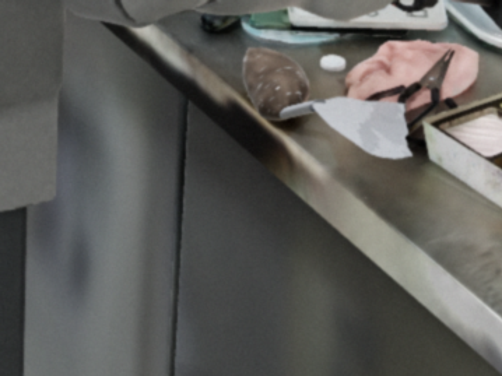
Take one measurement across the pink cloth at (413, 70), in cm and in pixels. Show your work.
Real size ≈ 13.0 cm
Edges: (352, 69), (477, 72)
Size in pixels = √((477 - 352)² + (72 - 69)²) = 125 px
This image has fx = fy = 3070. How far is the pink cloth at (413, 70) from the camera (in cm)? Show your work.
Depth = focal length · real size / size in pixels = 3070 · 13.0 / 125 = 319.3 cm
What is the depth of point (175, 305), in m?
3.276
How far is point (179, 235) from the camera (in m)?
3.231
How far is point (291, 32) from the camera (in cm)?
312.2
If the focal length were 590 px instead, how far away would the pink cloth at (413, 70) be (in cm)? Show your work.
Depth = focal length · real size / size in pixels = 590 · 13.0 / 125 = 61.4 cm
